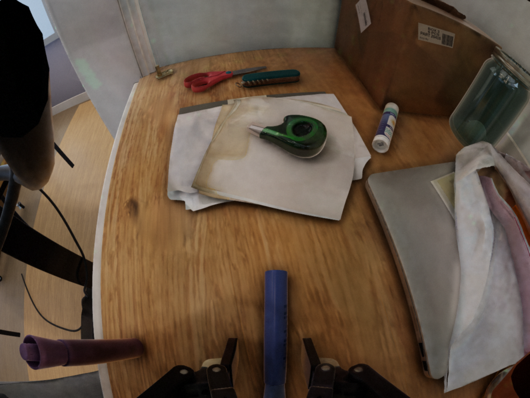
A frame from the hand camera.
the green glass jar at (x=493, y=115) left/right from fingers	right 31.8 cm
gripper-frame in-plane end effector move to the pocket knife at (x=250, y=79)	left 2.4 cm and up 29.5 cm
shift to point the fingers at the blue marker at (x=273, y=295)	right 0.2 cm and up 4.1 cm
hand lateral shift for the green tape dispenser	right 3.0 cm
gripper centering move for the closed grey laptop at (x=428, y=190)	right 17.7 cm and up 12.5 cm
